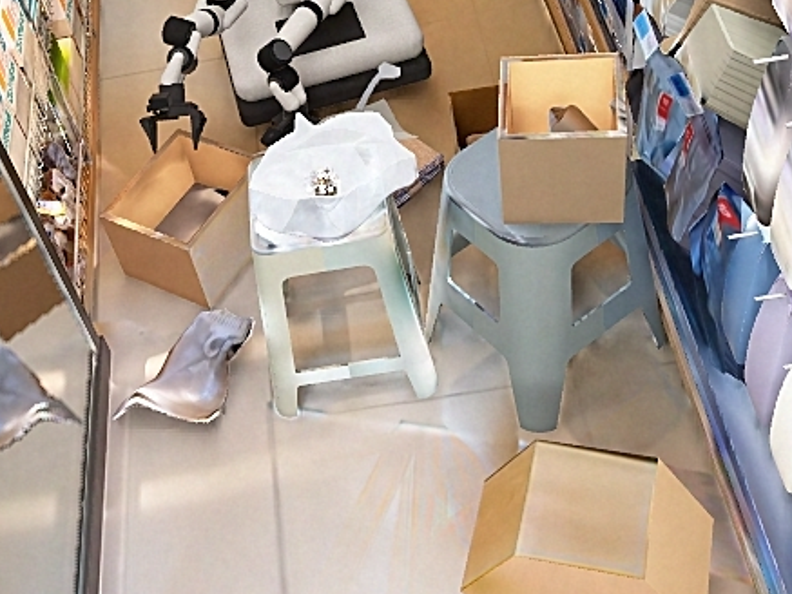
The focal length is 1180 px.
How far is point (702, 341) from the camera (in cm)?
218.7
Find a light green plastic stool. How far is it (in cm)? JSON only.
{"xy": [392, 258], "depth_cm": 212.2}
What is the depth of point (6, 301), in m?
2.016
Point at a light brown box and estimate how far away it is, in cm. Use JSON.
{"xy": [548, 527], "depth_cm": 179.2}
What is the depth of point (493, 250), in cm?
204.7
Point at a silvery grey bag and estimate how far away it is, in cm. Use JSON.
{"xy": [216, 337], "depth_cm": 251.6}
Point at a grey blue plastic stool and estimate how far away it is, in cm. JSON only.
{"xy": [470, 210], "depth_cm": 205.7}
